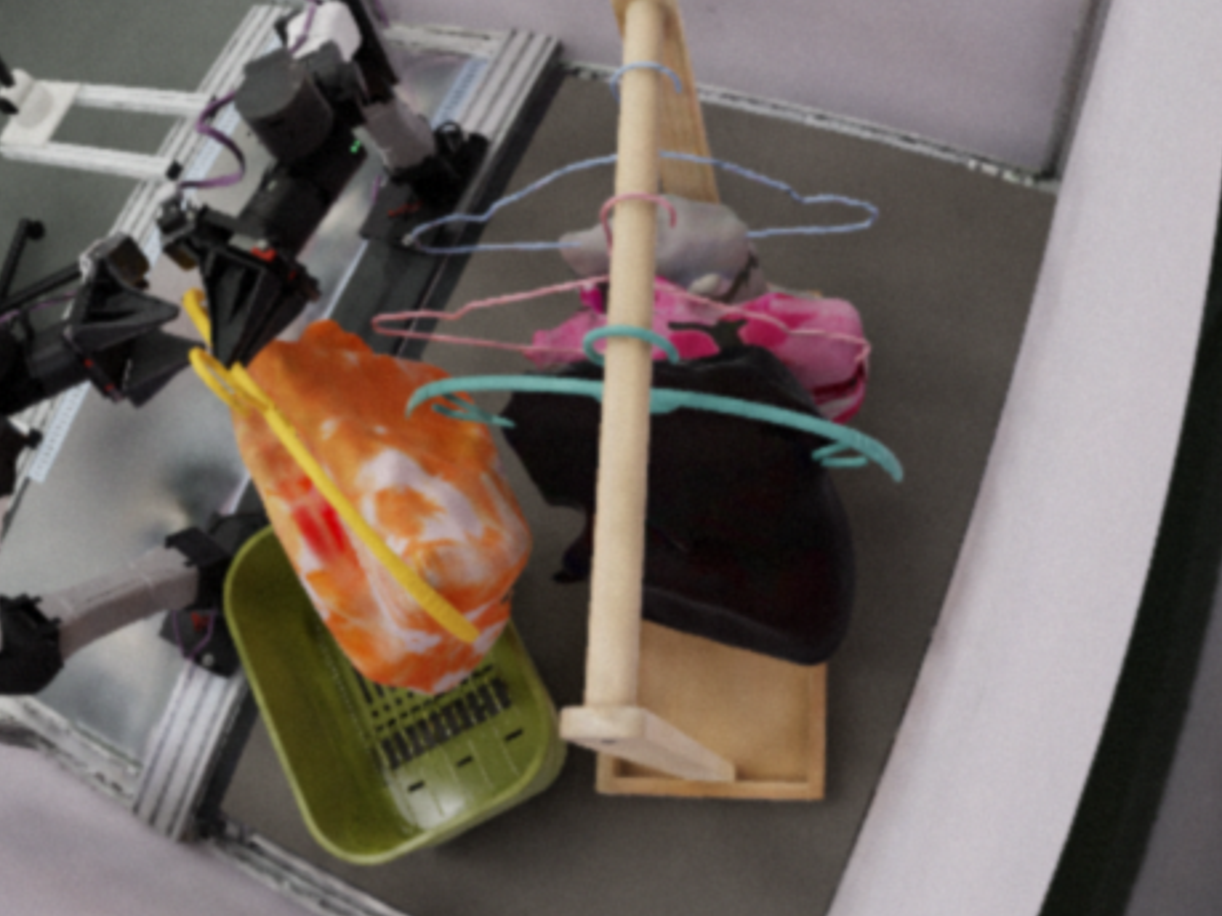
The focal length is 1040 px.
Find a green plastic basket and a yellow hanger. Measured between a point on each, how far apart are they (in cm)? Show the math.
Green plastic basket: pixel (310, 733), depth ≈ 109.2 cm
Yellow hanger: pixel (416, 592), depth ≈ 69.2 cm
Offset across the image ≈ 25.6 cm
Depth offset = 109.2 - 69.2 = 40.0 cm
Distance = √(offset across the image² + depth offset²) = √(25.6² + 40.0²) = 47.5 cm
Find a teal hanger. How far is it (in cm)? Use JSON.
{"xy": [866, 446], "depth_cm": 70.9}
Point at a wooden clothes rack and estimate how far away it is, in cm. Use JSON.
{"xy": [728, 706], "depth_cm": 110.5}
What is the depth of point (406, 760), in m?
1.171
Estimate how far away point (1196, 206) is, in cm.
21.6
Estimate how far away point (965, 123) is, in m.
1.237
